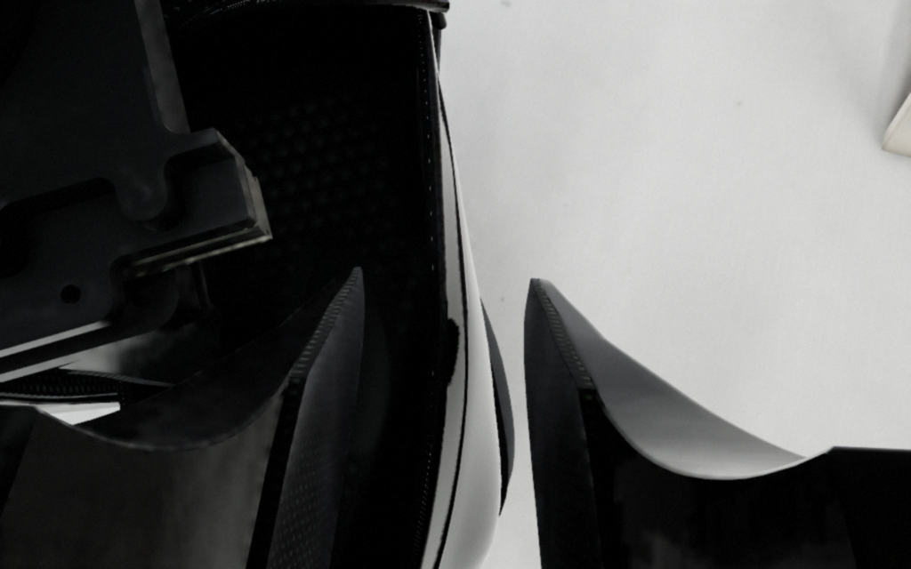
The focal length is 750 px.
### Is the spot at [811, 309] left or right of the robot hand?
Right

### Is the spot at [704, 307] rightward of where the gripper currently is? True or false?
True

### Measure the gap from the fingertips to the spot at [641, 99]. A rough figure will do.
26 centimetres

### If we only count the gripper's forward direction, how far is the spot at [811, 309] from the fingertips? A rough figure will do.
8 centimetres

